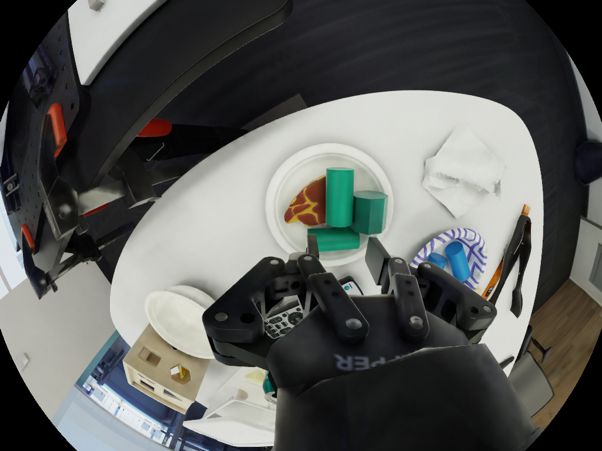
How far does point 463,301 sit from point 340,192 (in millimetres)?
154

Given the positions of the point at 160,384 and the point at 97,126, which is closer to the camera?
the point at 97,126

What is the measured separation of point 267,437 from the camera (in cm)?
34.7

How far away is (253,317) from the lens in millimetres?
78

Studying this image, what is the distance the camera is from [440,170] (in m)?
0.23

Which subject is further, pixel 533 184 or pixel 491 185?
pixel 533 184

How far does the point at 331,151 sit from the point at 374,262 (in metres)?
0.13

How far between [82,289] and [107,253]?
14.62 inches

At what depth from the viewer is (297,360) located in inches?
2.40

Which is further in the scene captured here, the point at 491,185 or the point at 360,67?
the point at 360,67

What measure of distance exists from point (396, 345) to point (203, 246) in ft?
0.95

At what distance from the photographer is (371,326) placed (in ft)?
0.25

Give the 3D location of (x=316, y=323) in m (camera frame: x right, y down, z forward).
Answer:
(0.006, 0.038, 0.078)

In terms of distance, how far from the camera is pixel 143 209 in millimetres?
1088

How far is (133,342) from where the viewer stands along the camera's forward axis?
42.7 centimetres

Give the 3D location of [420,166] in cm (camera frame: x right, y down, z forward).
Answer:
(15.0, -7.4, 24.0)

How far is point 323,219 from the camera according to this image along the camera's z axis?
25.5 cm
